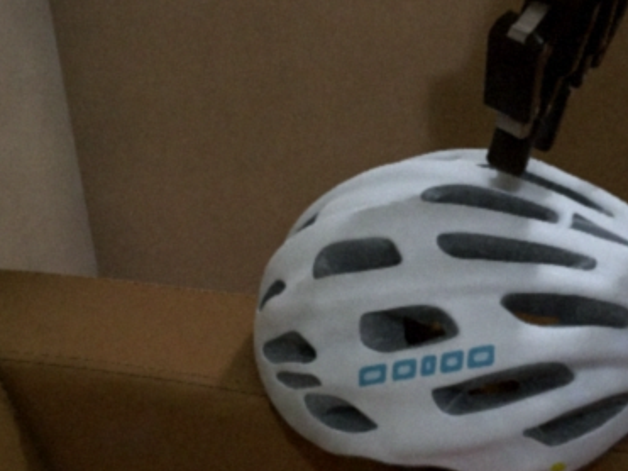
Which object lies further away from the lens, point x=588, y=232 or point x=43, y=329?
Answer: point x=43, y=329
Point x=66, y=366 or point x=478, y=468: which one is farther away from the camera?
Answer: point x=66, y=366
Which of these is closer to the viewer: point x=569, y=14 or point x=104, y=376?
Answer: point x=569, y=14
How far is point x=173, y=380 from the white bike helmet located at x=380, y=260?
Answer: roughly 0.167 m
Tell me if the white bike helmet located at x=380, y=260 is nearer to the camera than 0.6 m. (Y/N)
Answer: N
